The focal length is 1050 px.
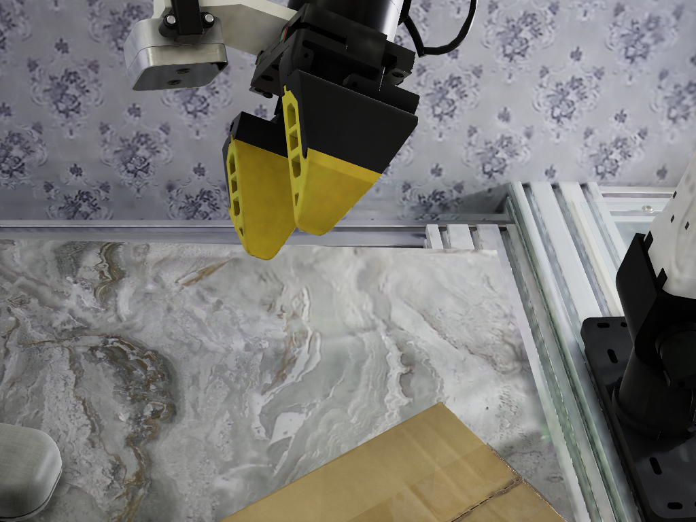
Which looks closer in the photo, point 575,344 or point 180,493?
point 180,493

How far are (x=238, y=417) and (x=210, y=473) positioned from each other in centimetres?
5.6

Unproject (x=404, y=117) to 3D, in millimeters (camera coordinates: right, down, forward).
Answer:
(26, -64, 471)

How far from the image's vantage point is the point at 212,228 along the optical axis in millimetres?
1044

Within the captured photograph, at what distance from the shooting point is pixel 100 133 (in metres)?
0.97

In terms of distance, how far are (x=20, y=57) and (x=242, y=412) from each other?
37.9 centimetres

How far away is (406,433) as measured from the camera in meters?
0.58

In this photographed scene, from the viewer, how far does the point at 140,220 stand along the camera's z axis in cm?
103.7

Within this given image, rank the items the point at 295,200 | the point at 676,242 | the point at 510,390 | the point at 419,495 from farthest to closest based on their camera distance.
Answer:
the point at 510,390 → the point at 676,242 → the point at 419,495 → the point at 295,200

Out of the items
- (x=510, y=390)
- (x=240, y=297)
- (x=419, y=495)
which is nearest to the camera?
(x=419, y=495)

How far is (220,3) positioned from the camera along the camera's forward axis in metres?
0.49

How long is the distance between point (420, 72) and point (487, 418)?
1.101 feet

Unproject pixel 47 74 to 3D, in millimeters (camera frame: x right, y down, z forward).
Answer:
(-267, -166, 930)

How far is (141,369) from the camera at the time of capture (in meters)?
0.82

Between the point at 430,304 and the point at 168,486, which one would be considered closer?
the point at 168,486

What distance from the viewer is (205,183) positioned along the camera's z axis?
1.02 metres

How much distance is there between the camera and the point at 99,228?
103.2 cm

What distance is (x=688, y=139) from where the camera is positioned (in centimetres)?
103.6

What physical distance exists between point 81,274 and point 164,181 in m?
0.15

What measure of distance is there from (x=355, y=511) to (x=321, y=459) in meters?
0.23

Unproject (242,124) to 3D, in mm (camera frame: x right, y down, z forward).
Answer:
(-56, -72, 549)

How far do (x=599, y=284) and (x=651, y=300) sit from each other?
0.25 metres
